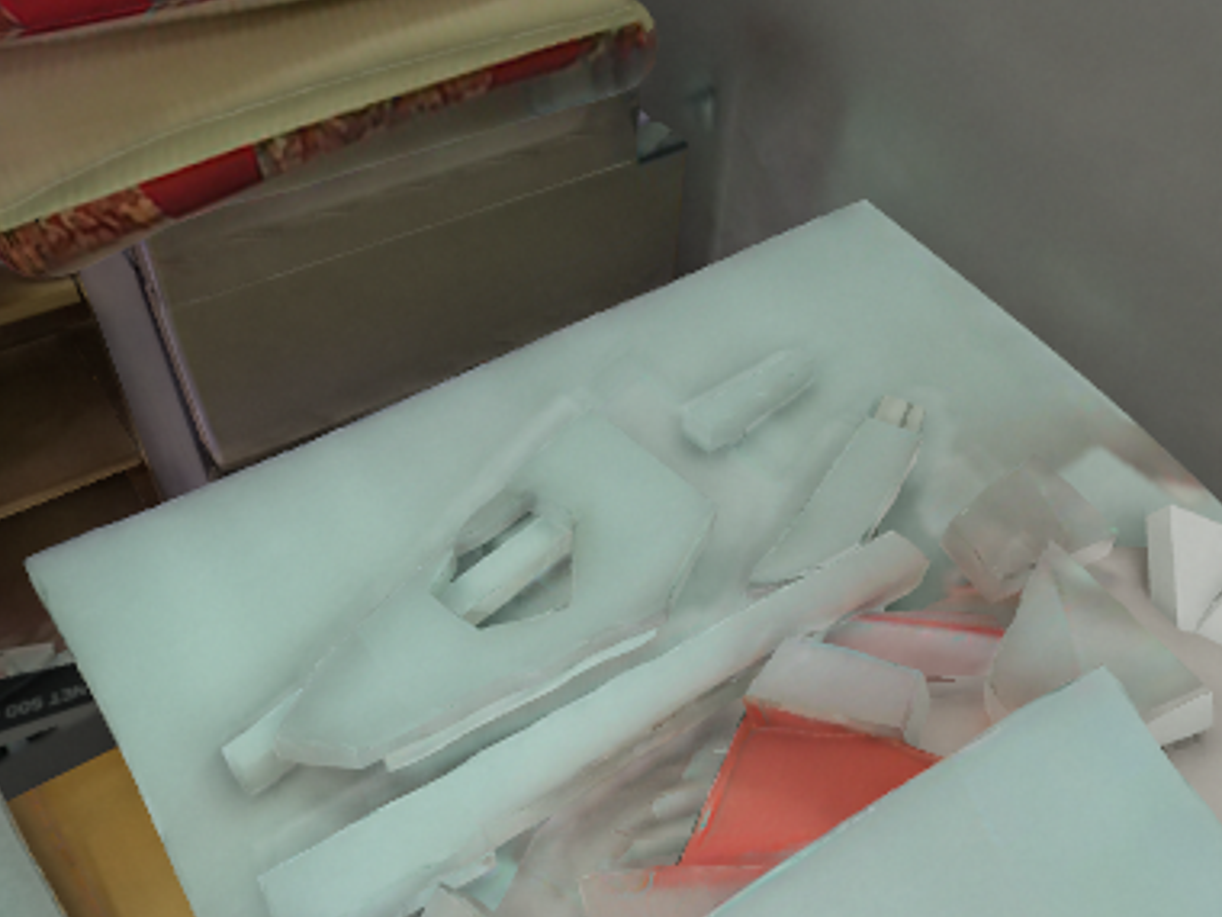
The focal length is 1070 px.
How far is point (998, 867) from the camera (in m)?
0.26
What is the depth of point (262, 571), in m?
0.46
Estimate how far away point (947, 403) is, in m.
0.56
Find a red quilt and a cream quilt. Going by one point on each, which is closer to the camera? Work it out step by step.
Red quilt: pixel (258, 159), depth: about 54.6 cm
Cream quilt: pixel (53, 101), depth: about 48.4 cm
Depths: 48.4 < 54.6
Closer to the camera: cream quilt
